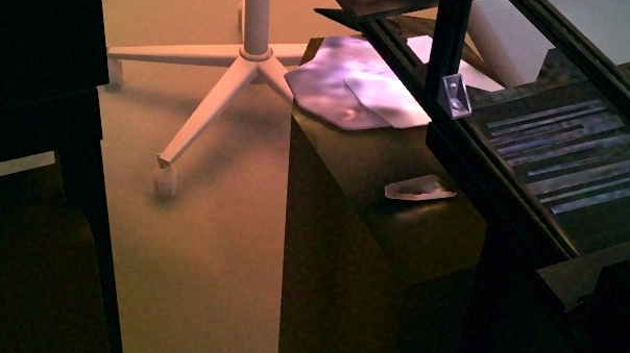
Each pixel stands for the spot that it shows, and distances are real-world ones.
Calculate the distance from the spot at (17, 332) to the spot at (78, 330). Round it. Answer in a sentence.
The spot at (78, 330) lies at a distance from the spot at (17, 332) of about 6 cm.
how far the spot at (343, 92) from the spot at (353, 58)
Round it. Answer in a sentence.
The actual distance between the spot at (343, 92) and the spot at (353, 58) is close to 7 cm.
Let me know whether the spot at (78, 330) is farther from the camera than 170 cm. Answer yes or no.
No
What's the camera's distance to the spot at (343, 92)? Round it. Answer in a sentence.
The distance from the camera to the spot at (343, 92) is 118 cm.
